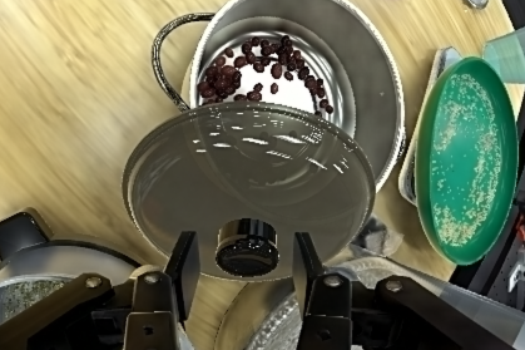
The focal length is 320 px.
### find the forward offset of the teal cup located at (513, 53) from the fingertips along the gripper's pointing direction
In mm, please. Number only.
160

### How much do the fingers need to go left or right to get in line with the green plate located at (500, 200)? In mm, please. Number only. Count right as positive.
268

### How far is the teal cup located at (513, 53) laterally from where the fingertips are? In mm, please. Number only. Positive means right.
299

### lateral/vertical alignment correction for the spot at (186, 94)
In mm, please. Number only. Use signs: + is right and up.
[-29, 68]

### Are the gripper fingertips closer than 200 millimetres to the spot at (168, 77)?
yes

